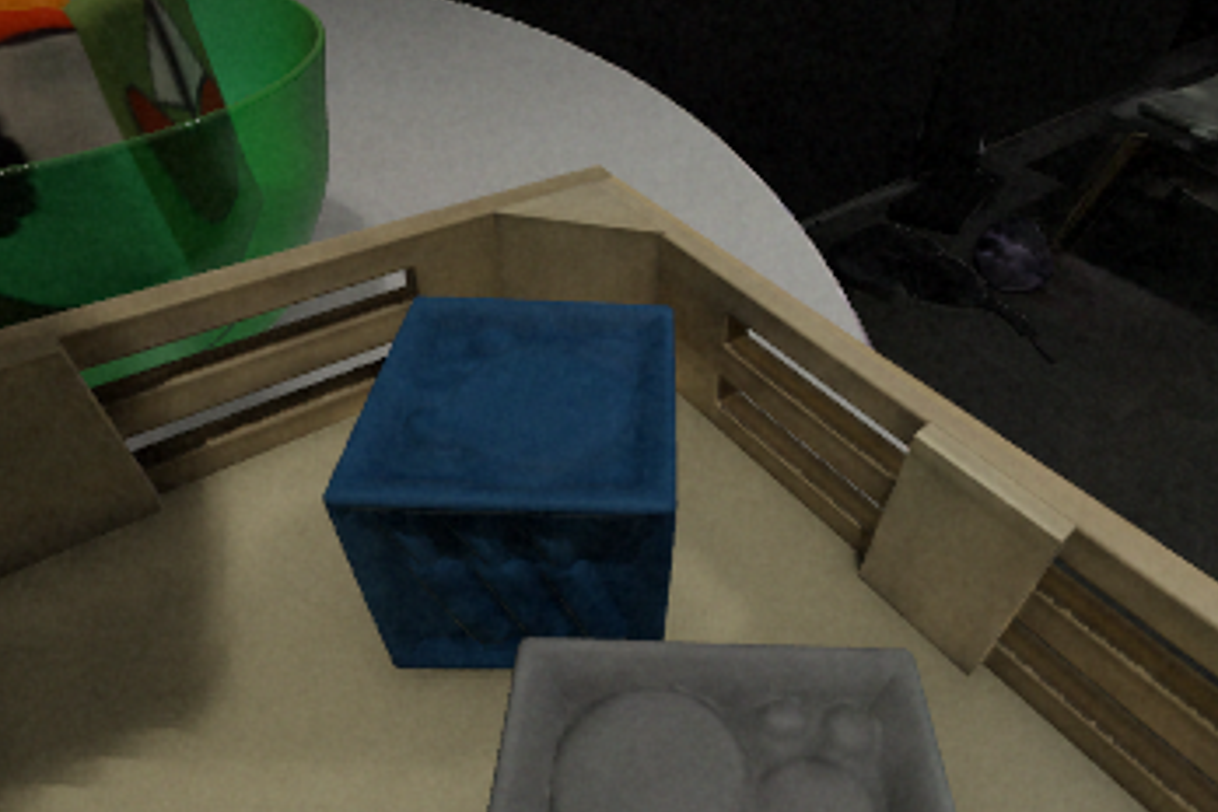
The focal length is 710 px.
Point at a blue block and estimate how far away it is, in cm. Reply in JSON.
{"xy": [491, 488], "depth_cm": 11.3}
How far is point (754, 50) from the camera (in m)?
1.347
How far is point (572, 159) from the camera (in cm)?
33.2
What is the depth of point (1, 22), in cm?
13.7
